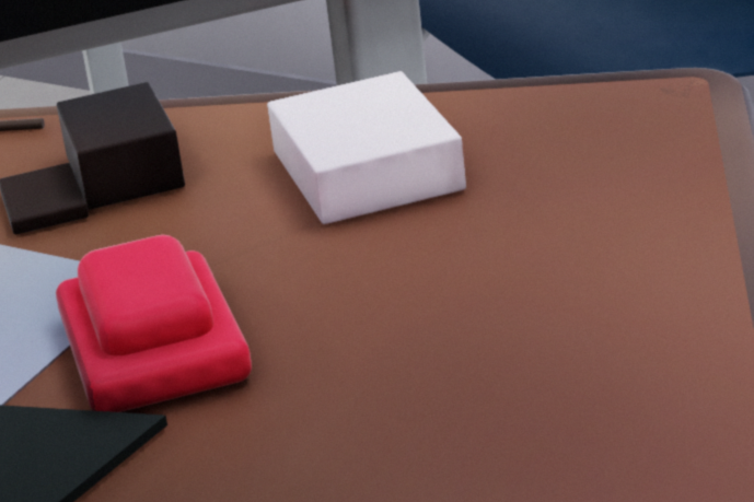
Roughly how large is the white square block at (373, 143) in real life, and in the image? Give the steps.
Physical span: about 5.5 cm
Opposite edges: (284, 166), (450, 124)
Apparent span = sqrt((450 - 284)^2 + (166 - 124)^2) = 171 px
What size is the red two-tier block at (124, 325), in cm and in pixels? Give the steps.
Physical span: about 4.2 cm
Opposite edges: (68, 340), (226, 300)
Apparent span = sqrt((226 - 68)^2 + (340 - 300)^2) = 163 px
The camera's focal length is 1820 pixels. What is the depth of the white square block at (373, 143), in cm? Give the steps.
Depth = focal length * physical span / apparent span = 1820 * 5.5 / 171 = 58.5 cm
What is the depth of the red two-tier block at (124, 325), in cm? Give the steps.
Depth = focal length * physical span / apparent span = 1820 * 4.2 / 163 = 46.9 cm
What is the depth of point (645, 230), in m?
0.511
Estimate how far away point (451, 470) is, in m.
0.422
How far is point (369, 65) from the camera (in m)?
0.941
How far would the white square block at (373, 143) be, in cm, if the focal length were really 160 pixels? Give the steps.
Depth = focal length * physical span / apparent span = 160 * 5.5 / 171 = 5.1 cm
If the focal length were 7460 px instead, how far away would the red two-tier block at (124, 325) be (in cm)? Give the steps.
Depth = focal length * physical span / apparent span = 7460 * 4.2 / 163 = 192.2 cm
